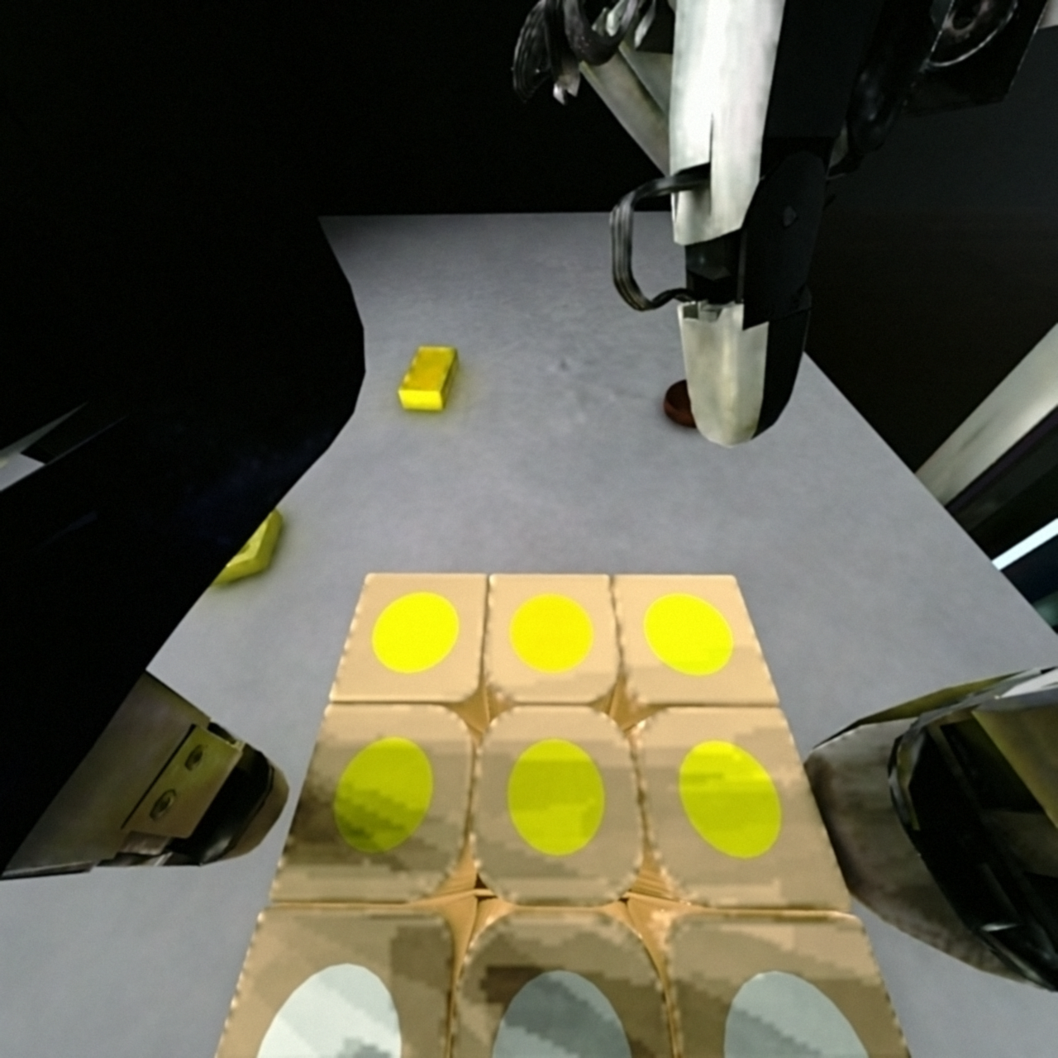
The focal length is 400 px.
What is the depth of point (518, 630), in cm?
8.7
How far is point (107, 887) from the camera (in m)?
0.128
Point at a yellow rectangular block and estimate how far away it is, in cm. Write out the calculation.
Position in the image: (436, 384)
Opposite edges: (408, 370), (452, 385)
Size in pixels = √((452 − 408)² + (385 − 370)²) = 46 px
Physical size ≈ 3.2 cm
Depth = focal length × physical size / size in pixels = 400 × 3.2 / 46 = 27.8 cm
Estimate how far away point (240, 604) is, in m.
0.189
